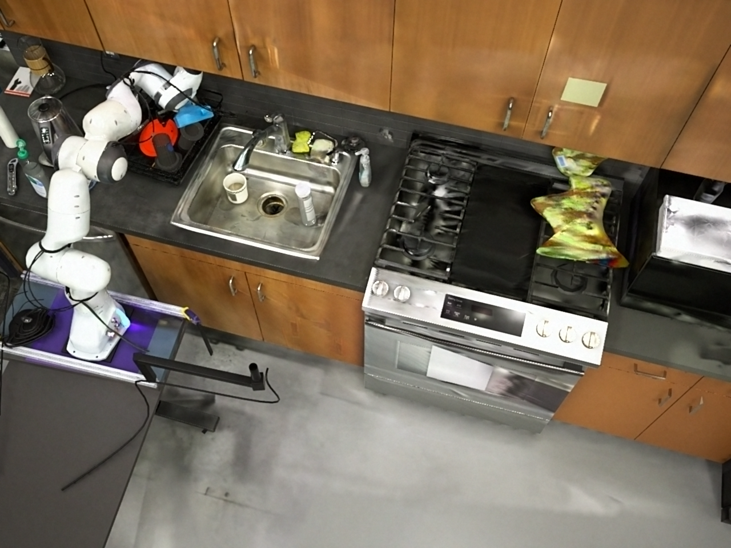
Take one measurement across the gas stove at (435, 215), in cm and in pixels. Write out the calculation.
True size ≈ 24.1 cm
Endpoints: (392, 204), (461, 222)
Size in pixels = √((461 − 392)² + (222 − 204)²) = 71 px
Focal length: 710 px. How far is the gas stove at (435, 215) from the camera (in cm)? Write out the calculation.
Distance = focal length × true size / size in pixels = 710 × 24.1 / 71 = 241.0 cm
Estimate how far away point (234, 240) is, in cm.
245.9
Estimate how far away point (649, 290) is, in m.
2.207
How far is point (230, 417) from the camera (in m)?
3.035
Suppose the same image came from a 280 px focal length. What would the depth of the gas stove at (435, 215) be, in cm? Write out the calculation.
Distance = focal length × true size / size in pixels = 280 × 24.1 / 71 = 95.0 cm
